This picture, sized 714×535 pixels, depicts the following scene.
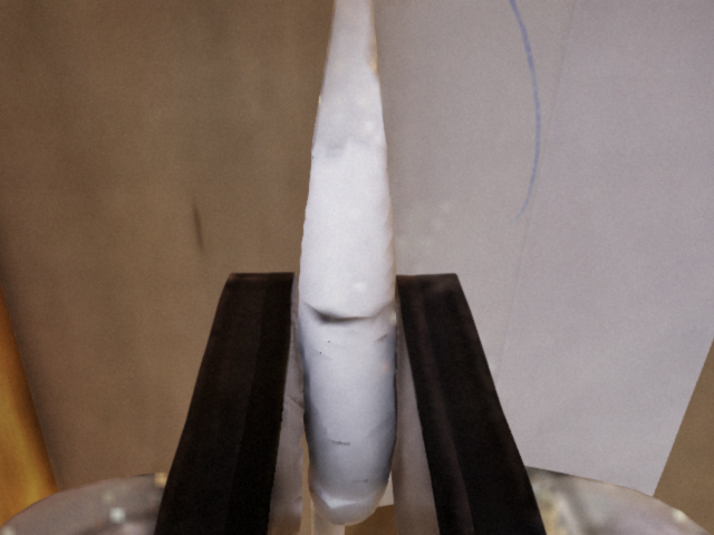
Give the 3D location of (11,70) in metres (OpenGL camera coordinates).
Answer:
(-0.086, 0.049, -0.178)

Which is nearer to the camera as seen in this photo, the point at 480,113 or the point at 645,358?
the point at 480,113

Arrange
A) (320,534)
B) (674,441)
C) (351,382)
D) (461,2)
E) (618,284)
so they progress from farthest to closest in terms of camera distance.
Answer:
(674,441), (618,284), (461,2), (320,534), (351,382)

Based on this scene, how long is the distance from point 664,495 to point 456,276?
0.217 m

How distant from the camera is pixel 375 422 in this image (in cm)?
6.6

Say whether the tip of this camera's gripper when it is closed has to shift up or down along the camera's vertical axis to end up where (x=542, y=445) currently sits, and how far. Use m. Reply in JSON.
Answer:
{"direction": "down", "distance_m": 0.049}

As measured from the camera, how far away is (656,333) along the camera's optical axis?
0.217m

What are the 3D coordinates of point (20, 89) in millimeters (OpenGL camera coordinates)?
(-85, 45, -180)

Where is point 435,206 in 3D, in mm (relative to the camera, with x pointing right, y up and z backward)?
(20, 16, -188)

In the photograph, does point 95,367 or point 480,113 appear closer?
point 480,113

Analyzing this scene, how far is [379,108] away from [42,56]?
14.1cm

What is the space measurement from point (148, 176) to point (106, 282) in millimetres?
37

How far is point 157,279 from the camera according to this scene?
0.207 m

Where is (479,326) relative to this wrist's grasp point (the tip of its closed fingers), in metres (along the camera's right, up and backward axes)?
(0.036, -0.008, -0.134)

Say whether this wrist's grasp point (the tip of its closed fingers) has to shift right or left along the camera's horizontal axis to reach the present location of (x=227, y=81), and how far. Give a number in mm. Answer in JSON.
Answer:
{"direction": "left", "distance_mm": 32}

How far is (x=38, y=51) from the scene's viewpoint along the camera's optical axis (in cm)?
17.6

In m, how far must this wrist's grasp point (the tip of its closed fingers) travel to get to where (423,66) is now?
0.108

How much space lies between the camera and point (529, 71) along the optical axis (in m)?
0.177

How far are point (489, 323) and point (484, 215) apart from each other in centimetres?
3.6

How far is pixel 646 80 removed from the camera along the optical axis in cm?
18.0

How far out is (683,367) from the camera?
22.3cm

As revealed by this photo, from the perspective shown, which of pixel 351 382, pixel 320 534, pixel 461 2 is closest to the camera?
pixel 351 382

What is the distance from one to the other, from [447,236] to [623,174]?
0.048 meters

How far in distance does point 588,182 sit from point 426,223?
44 mm

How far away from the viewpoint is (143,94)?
181mm

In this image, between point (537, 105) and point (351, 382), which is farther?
point (537, 105)

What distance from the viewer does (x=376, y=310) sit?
0.062 meters
